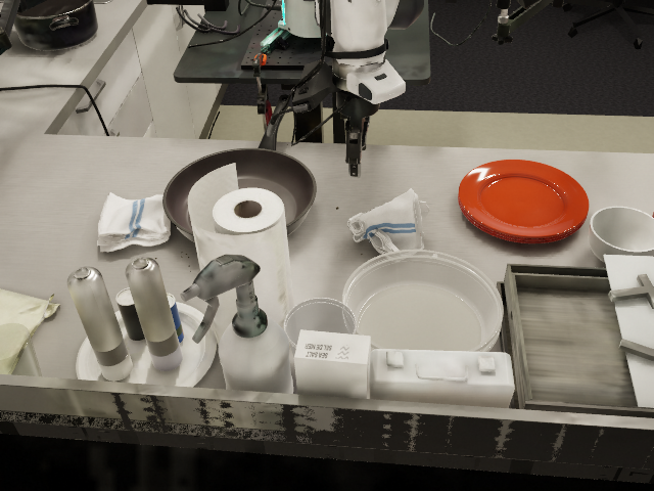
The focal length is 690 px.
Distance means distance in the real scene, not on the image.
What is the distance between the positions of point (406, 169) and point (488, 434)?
72.5cm

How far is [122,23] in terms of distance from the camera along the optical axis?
2.176 meters

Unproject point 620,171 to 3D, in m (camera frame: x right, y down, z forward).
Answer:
(0.645, -0.163, 1.510)

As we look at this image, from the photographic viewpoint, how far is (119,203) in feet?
4.686

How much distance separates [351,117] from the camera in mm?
1162

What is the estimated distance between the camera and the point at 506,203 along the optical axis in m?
1.412

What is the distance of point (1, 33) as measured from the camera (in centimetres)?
136.2

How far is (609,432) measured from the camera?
930mm

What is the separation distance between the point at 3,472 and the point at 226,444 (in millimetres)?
753

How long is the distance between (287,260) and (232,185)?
165 millimetres

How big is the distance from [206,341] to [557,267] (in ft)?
1.995

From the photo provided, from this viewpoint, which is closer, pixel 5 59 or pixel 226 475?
pixel 226 475

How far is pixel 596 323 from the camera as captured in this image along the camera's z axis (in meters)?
1.118

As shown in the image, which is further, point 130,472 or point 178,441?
point 130,472

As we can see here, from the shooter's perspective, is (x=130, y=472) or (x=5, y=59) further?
(x=5, y=59)

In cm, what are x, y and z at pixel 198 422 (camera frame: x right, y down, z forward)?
(-19.7, 27.2, 105.4)

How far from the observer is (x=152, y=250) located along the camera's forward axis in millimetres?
1362
